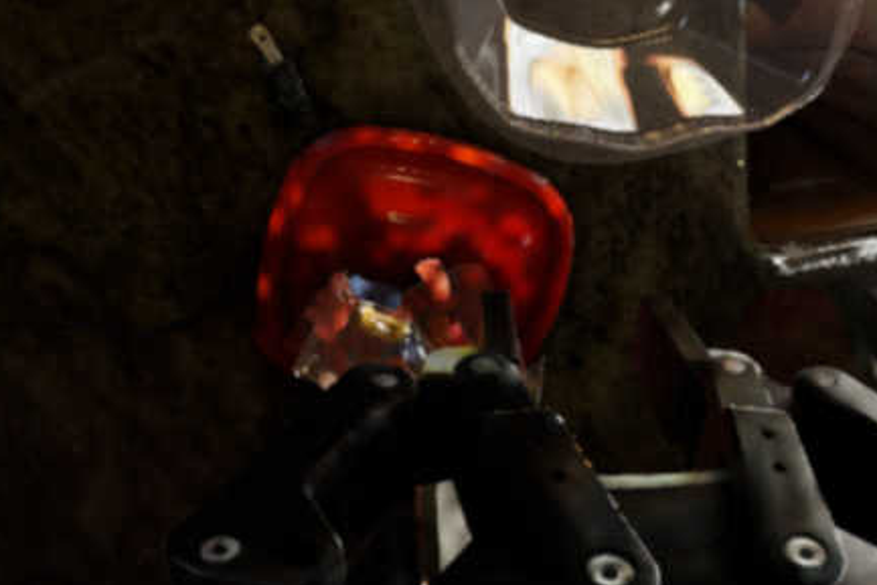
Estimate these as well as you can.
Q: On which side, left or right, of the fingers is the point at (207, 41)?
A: left
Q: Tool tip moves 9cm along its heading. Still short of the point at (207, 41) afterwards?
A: yes
